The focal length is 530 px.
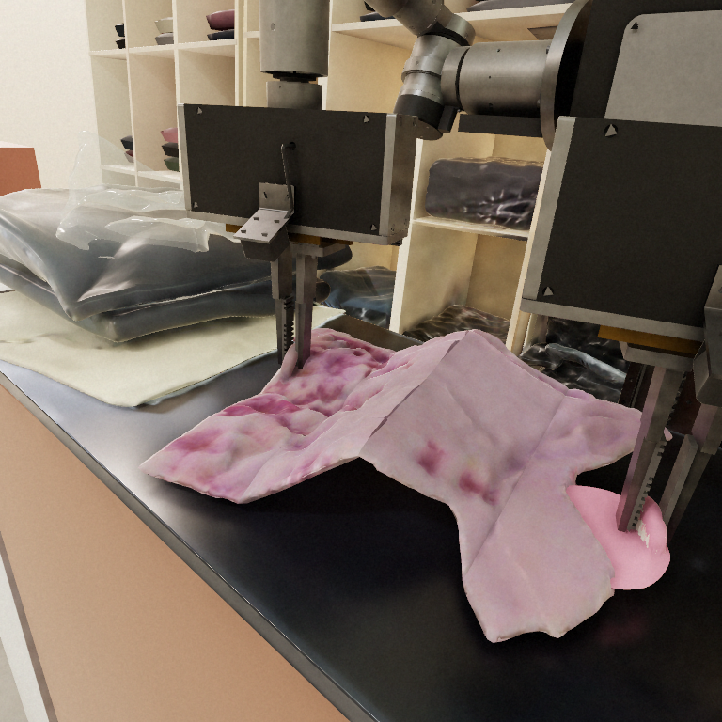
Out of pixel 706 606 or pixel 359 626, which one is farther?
pixel 706 606

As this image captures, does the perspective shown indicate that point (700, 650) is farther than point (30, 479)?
No

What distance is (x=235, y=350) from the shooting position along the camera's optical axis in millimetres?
492

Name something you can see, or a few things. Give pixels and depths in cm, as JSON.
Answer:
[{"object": "clear plastic bag", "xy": [110, 180], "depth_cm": 58.6}]

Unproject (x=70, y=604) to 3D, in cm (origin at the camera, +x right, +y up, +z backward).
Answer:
(-28.7, -24.0, -52.3)

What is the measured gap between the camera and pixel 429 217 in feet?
4.25

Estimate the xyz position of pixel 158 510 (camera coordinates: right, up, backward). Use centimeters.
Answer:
(-11.4, -8.4, -29.7)

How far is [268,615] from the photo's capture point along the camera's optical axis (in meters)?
0.24

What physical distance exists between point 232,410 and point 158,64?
6.557 ft

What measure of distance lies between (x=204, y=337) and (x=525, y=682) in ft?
1.32

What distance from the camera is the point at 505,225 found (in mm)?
1160

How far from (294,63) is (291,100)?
0.02 metres

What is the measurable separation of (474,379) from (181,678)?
0.923 feet

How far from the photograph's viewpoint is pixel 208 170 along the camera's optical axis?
371 mm

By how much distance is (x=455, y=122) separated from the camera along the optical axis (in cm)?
128.2

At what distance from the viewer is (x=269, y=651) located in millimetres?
257

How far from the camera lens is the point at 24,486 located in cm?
50.2

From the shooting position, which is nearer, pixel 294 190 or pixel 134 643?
pixel 294 190
